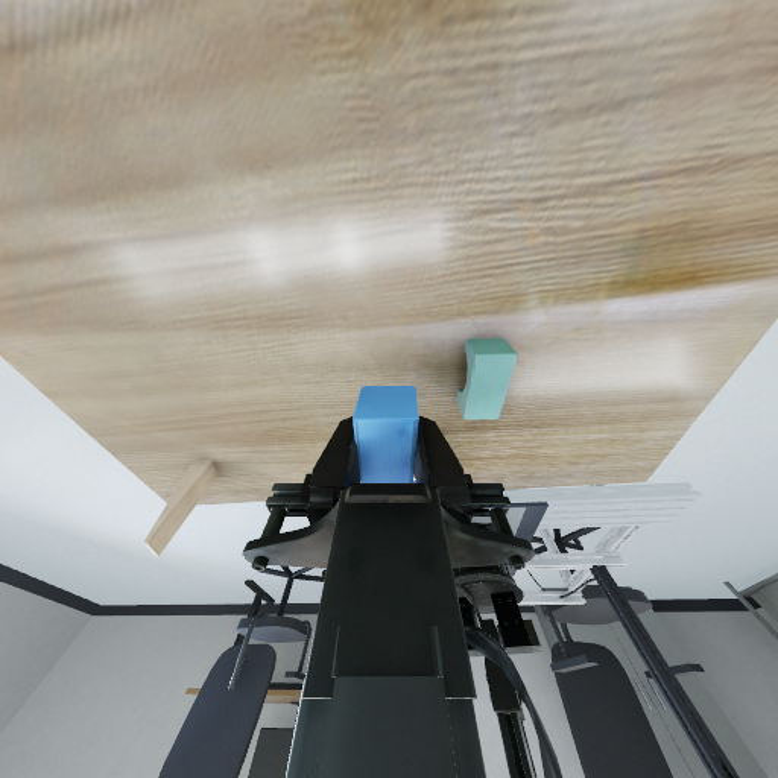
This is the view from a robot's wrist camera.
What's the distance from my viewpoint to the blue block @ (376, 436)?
109 mm

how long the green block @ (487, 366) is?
66 mm

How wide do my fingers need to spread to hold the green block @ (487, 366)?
32 mm

